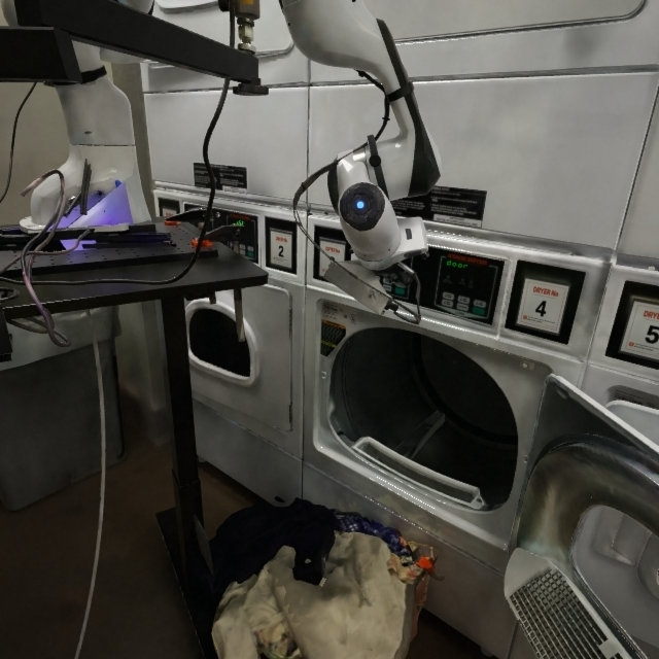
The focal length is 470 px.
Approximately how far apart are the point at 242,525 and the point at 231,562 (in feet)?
0.390

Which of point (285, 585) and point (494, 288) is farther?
point (285, 585)

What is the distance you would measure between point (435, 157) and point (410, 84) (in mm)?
109

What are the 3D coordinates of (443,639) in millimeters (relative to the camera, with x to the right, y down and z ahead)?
(315, 859, 1313)

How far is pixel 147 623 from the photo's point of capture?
1338 mm

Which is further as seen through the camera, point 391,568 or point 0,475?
point 0,475

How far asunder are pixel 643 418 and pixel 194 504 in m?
1.007

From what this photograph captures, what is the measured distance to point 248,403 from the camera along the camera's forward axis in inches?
60.44

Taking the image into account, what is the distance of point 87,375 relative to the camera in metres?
1.757

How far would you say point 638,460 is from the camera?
27.12 inches

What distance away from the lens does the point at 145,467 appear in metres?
1.951

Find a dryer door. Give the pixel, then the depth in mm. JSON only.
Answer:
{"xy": [588, 530], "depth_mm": 821}

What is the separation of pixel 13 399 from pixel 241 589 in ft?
3.380

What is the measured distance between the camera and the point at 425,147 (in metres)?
0.725

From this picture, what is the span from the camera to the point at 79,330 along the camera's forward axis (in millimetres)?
1669

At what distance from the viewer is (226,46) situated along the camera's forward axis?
1.419 ft

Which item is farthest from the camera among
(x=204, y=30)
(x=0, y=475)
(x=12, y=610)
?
(x=0, y=475)

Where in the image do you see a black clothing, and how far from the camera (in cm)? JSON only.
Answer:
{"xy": [298, 522], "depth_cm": 129.2}

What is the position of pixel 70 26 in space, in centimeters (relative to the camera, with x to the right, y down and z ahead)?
(-14.5, -17.0, 26.6)
